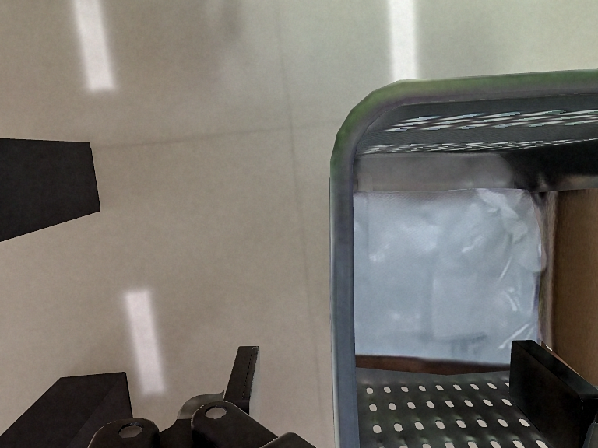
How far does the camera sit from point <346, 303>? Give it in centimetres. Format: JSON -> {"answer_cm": 24.3}
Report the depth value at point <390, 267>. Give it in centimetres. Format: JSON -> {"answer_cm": 66.1}
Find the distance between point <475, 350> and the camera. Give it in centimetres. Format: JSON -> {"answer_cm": 65.8}
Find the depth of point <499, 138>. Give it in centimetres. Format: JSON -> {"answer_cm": 43.4}
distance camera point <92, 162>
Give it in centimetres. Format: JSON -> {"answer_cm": 73.0}
